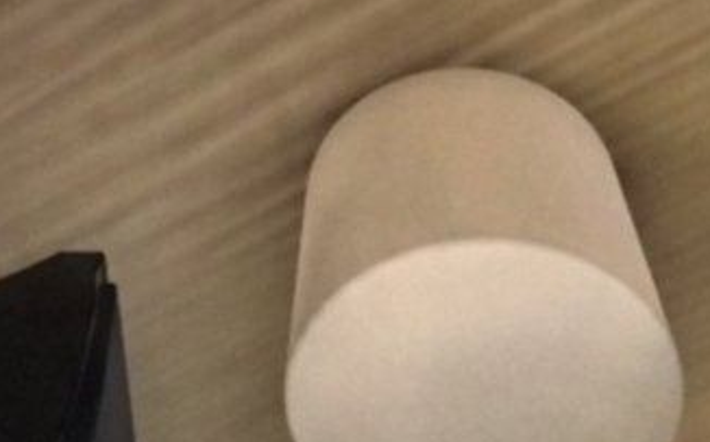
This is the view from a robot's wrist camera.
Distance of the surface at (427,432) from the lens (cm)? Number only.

9

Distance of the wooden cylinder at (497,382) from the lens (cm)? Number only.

9

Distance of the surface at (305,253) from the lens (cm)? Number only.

10

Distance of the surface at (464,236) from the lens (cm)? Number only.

9

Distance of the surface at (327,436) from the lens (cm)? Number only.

9

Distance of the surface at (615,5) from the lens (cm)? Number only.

11

